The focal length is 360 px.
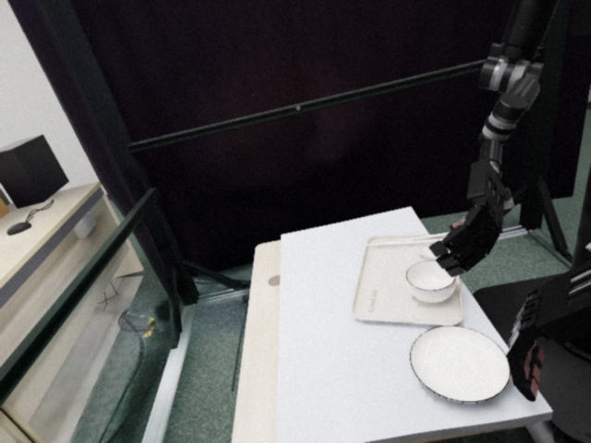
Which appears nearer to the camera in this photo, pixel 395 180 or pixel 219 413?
pixel 219 413

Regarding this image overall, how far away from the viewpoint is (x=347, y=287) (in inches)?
40.16

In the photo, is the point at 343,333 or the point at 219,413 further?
the point at 219,413

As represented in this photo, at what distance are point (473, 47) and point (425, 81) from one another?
54.6 centimetres

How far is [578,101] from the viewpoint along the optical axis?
2.019 meters

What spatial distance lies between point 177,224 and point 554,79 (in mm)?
2124

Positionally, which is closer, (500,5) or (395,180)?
(500,5)

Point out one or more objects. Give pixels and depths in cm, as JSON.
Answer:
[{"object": "white plate", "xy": [449, 362], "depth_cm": 73.7}, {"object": "white bowl", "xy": [429, 281], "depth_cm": 94.0}]

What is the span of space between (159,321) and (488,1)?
2.468 metres

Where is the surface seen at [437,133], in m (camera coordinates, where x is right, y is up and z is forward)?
(0.852, 0.530, 2.161)

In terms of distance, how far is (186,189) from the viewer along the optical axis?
2.123 m

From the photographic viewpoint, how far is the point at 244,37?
5.854 feet

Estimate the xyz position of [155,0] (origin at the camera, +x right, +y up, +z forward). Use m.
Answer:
(-0.653, 1.032, 1.678)

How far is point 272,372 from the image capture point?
84.9 cm

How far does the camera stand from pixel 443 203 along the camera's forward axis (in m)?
2.385

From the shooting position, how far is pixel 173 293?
194.7 cm

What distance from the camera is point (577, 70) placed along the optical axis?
76.31 inches

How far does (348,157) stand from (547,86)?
3.408 ft
